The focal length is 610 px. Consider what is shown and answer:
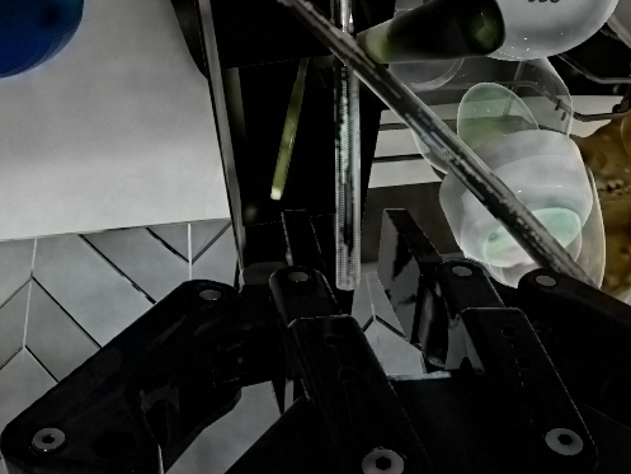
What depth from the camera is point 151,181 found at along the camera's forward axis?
47.5cm

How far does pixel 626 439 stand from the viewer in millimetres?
85

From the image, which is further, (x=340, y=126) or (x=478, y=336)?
(x=340, y=126)

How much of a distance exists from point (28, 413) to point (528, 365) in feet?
0.25

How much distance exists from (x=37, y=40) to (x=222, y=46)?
5.7 centimetres

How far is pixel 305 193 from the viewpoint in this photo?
0.25m

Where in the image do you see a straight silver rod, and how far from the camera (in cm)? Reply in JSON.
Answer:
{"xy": [344, 239], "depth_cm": 18.5}

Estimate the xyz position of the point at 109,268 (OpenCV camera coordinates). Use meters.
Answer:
(-0.178, 0.029, 0.508)

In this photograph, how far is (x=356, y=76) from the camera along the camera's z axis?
0.17 meters

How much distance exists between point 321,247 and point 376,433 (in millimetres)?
285

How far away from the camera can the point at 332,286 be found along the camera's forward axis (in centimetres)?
35.0

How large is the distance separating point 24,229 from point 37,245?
0.02 meters

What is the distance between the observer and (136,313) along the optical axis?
0.49 meters

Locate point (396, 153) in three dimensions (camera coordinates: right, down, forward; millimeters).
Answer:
(66, -67, 487)

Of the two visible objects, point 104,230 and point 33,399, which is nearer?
point 33,399

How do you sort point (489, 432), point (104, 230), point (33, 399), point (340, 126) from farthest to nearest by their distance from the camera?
point (104, 230) > point (33, 399) > point (340, 126) > point (489, 432)

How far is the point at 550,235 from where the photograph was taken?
13.4cm

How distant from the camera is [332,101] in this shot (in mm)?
282
